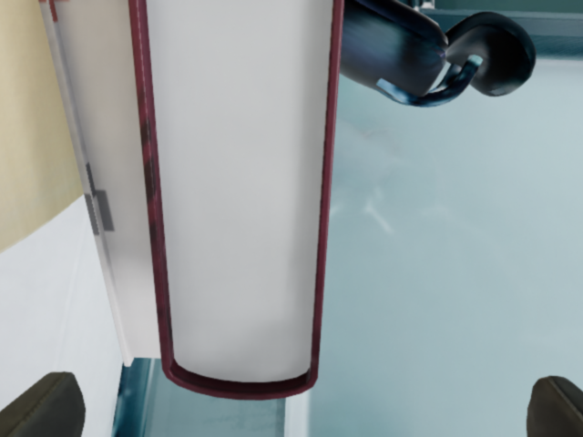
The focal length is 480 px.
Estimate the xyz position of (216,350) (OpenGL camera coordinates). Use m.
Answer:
(-0.020, -0.036, -0.130)

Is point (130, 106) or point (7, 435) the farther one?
point (130, 106)

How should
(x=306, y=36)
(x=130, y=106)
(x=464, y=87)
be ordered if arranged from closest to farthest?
(x=306, y=36)
(x=130, y=106)
(x=464, y=87)

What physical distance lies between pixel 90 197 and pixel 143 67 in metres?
0.081

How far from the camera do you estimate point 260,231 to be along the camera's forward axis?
116 mm

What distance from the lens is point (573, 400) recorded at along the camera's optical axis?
88 mm

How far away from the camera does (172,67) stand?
10.2 centimetres

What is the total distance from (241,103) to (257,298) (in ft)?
0.162

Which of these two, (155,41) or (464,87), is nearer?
(155,41)

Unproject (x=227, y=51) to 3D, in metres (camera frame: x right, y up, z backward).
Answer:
(-0.013, 0.035, -0.100)

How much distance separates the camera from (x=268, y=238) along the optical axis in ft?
0.382

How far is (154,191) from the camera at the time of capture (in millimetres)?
108

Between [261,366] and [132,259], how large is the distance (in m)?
0.077

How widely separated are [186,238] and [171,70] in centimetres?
4.0

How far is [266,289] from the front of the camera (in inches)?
4.81

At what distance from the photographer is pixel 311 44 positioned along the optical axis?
0.099m

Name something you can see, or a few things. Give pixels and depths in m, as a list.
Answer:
- dark red hardcover book (234, 243): 0.117 m

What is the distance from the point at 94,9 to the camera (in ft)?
0.444
